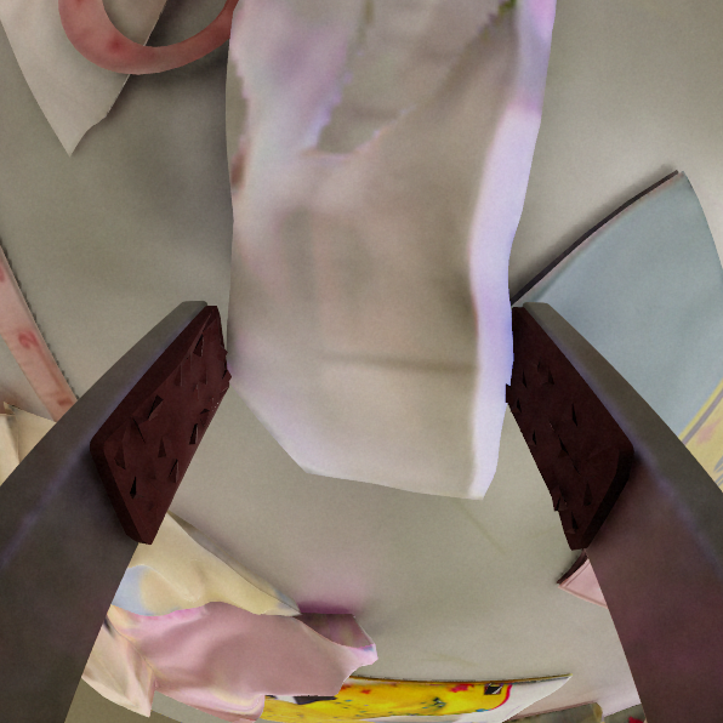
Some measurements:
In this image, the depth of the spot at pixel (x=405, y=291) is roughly 67 millimeters.
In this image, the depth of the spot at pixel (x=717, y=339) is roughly 97 millimeters.
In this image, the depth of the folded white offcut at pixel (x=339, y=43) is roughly 40 millimeters.
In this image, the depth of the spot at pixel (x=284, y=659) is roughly 164 millimeters.
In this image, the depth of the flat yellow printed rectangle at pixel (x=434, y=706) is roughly 240 millimeters.
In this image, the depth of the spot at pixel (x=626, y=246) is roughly 88 millimeters.
